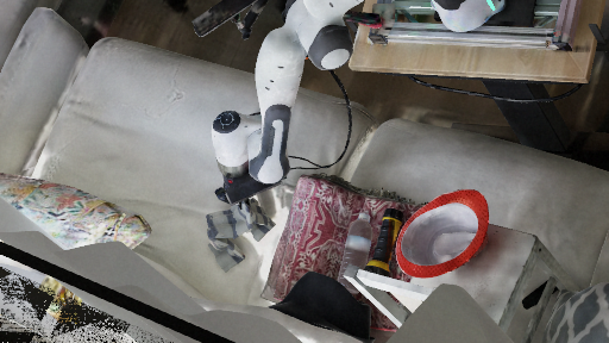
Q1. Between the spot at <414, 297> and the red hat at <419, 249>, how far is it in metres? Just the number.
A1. 0.30

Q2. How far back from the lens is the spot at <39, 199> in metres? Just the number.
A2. 4.46

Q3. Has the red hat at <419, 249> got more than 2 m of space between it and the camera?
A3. yes

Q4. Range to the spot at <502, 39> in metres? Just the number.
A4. 4.12

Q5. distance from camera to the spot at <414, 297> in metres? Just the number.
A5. 3.83

